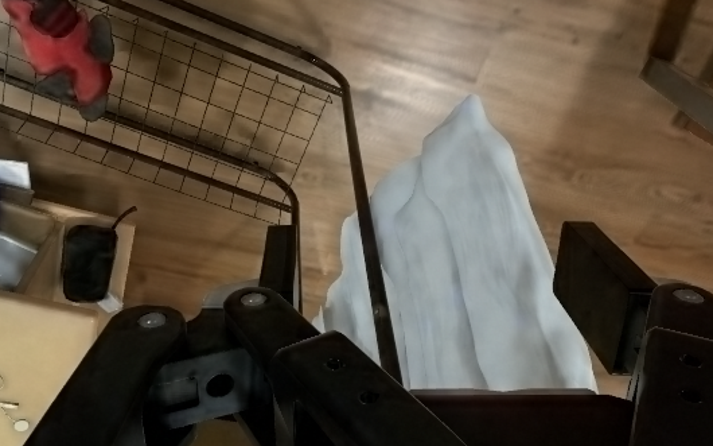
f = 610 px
- Looking at this photo, is pixel (11, 2) or pixel (515, 151) farther from where the picture was taken?
1: pixel (11, 2)
2: pixel (515, 151)
- 2
- depth from camera for the red gloves at (71, 50)
1: 1.1 m
2: 0.6 m
- 1
- The clothes rack at (369, 249) is how far from the camera?
1: 2.4 m
2: 1.4 m
3: 0.8 m
4: 4.3 m
- 3
